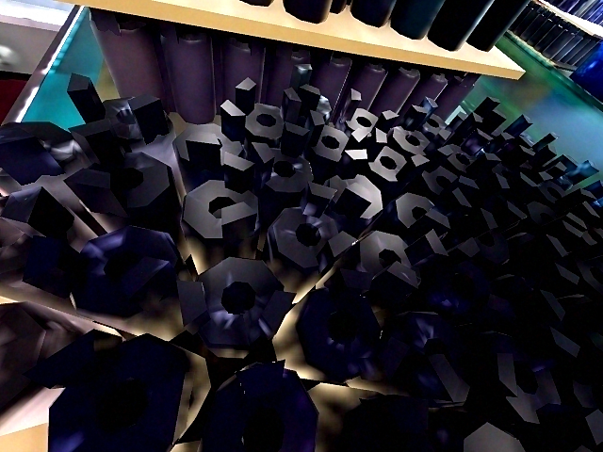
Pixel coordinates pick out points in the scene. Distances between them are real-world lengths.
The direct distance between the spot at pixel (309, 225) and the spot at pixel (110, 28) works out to 13 cm.
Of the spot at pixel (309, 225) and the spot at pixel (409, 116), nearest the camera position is the spot at pixel (309, 225).
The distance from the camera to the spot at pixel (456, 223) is 10 cm.
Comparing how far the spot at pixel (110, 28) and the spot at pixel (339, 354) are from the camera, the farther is the spot at pixel (110, 28).
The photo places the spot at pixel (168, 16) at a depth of 10 cm.
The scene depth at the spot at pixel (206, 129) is 9 cm.
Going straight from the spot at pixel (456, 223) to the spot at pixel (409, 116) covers 6 cm.
